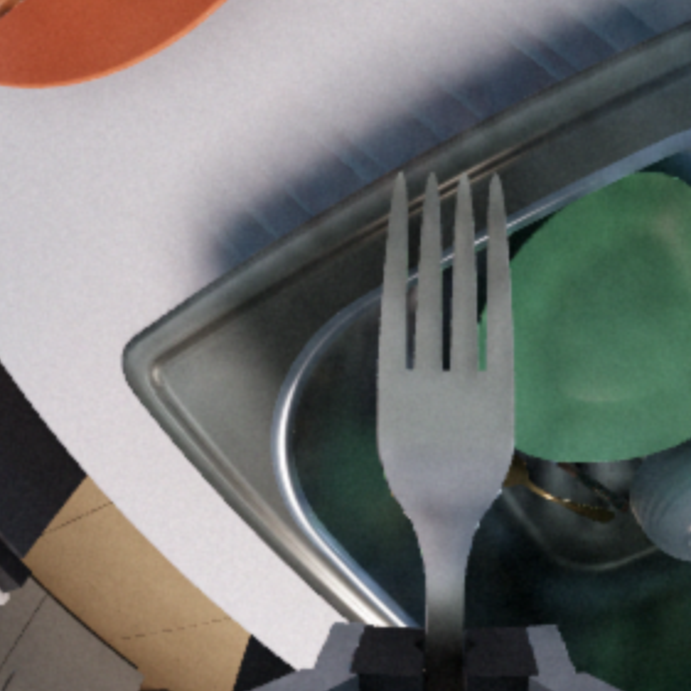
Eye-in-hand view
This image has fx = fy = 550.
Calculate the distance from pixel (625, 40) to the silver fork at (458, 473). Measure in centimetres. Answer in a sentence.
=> The distance separating pixel (625, 40) and the silver fork at (458, 473) is roughly 17.3 centimetres.
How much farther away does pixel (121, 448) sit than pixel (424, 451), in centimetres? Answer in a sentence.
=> The additional distance from the camera to pixel (121, 448), beyond pixel (424, 451), is 20.1 centimetres.
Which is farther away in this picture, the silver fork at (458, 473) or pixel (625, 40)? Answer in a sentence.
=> In this photo, of the silver fork at (458, 473) and pixel (625, 40), the more distant one is pixel (625, 40).
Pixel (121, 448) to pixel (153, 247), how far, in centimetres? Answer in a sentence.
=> The distance of pixel (121, 448) from pixel (153, 247) is about 12.3 centimetres.
